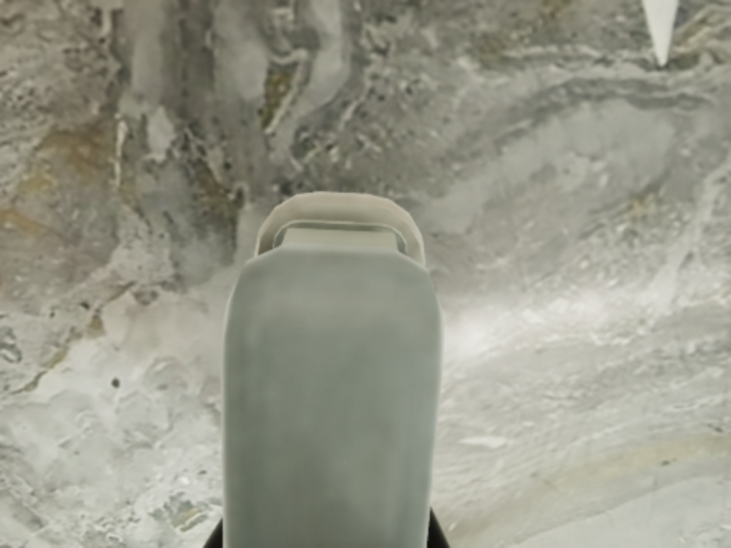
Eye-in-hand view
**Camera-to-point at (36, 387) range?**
148 mm

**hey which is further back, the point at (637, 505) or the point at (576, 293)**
the point at (637, 505)

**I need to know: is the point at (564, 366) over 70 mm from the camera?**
yep

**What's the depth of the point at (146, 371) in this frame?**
146 mm

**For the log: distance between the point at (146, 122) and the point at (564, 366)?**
117 mm

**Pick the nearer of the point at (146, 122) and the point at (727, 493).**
the point at (146, 122)

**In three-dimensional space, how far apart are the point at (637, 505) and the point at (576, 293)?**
71 mm

